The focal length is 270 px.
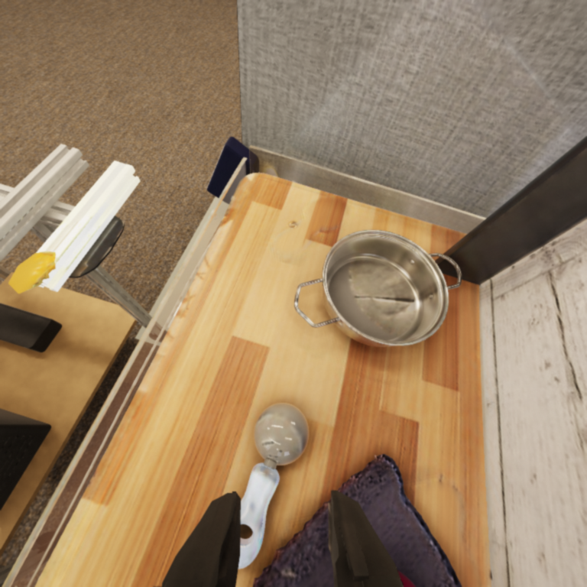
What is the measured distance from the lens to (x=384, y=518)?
0.160m

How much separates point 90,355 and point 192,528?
49.2cm

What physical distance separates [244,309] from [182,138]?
3.604 feet

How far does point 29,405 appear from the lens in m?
0.476

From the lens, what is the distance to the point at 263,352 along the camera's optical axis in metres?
0.205

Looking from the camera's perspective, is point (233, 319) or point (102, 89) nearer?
point (233, 319)

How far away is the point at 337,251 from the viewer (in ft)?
0.734

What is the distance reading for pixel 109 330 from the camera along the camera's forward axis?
546 mm

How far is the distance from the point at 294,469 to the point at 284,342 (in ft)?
0.274

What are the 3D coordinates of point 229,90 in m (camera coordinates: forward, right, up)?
(1.214, -0.283, 0.900)

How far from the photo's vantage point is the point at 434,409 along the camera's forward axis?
7.92 inches

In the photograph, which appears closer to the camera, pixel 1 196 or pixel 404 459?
pixel 404 459

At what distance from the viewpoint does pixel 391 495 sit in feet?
0.544

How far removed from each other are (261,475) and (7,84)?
1699 millimetres

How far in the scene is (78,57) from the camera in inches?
46.95

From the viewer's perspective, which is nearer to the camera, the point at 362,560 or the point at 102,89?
the point at 362,560

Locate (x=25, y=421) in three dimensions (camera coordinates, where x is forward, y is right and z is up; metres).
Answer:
(0.431, -0.422, -0.202)

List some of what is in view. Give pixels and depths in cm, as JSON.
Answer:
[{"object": "metal pot", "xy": [400, 287], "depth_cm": 24.2}, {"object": "blue handled utensil", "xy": [277, 429], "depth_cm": 16.6}]
